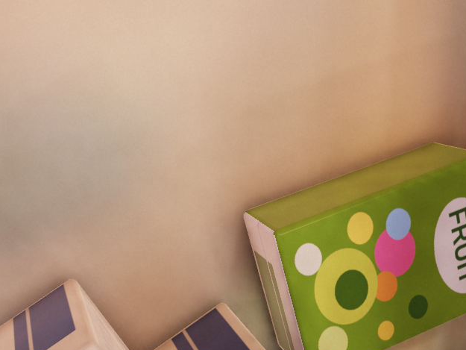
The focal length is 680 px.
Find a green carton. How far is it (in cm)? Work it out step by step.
Position in the image: (435, 204)
Endpoints: (353, 171), (413, 337)
Apparent size = √((413 − 353)² + (337 − 171)²) = 177 px
Actual size ≈ 7.1 cm
Distance from the camera = focal length × actual size ÷ apparent size = 680 × 7.1 ÷ 177 = 27.3 cm
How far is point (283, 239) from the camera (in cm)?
24.1
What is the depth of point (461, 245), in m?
0.27
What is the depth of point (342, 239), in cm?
25.0
